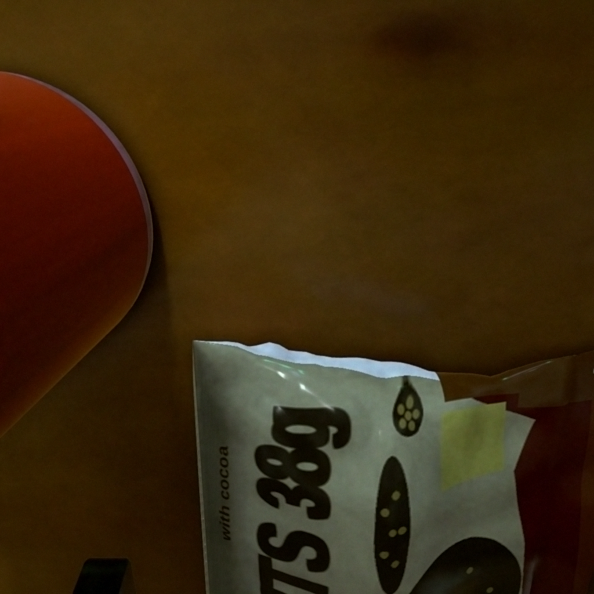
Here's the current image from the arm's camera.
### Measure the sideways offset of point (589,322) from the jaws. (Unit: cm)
3.7 centimeters right.

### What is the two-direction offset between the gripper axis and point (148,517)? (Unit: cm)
5.0 centimeters left, 1.9 centimeters down.

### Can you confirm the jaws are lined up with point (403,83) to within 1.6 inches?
No.

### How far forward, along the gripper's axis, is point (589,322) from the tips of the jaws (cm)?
Roughly 1.3 centimeters.

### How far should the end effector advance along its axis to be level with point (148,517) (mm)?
Roughly 21 millimeters.

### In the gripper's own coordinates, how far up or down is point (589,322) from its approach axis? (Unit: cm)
3.9 centimeters up.

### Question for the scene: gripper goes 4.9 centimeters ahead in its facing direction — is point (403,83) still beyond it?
No.

